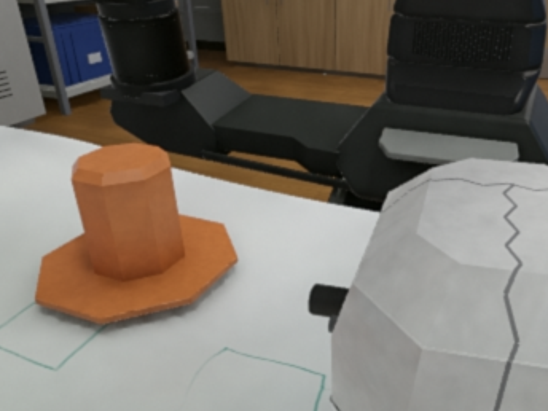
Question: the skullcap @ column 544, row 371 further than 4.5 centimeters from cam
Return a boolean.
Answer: True

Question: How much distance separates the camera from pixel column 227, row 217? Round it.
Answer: 39 centimeters.

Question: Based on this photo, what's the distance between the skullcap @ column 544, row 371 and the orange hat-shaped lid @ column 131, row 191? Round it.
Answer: 23 centimeters.

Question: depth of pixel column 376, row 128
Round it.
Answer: 50 centimeters.

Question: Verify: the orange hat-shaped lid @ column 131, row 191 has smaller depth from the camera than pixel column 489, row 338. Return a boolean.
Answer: False

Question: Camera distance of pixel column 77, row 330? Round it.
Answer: 29 centimeters.

